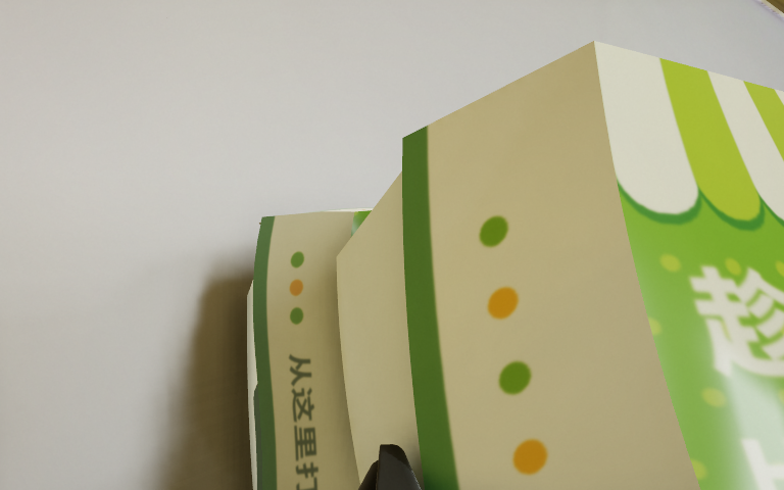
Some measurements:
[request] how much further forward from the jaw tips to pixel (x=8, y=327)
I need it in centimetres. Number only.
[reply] 6.6
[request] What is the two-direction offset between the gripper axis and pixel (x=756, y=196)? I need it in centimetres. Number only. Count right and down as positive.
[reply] 4.9, -4.5
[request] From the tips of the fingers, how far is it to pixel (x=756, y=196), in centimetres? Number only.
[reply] 6.7
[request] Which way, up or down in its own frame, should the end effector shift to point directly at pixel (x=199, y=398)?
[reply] down
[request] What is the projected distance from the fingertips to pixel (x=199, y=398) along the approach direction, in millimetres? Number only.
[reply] 74
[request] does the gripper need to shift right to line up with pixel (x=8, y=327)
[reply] No.
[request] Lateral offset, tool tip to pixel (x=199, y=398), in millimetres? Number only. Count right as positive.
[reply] -54
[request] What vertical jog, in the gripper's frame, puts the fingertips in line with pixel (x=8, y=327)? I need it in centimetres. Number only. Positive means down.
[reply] 1.6
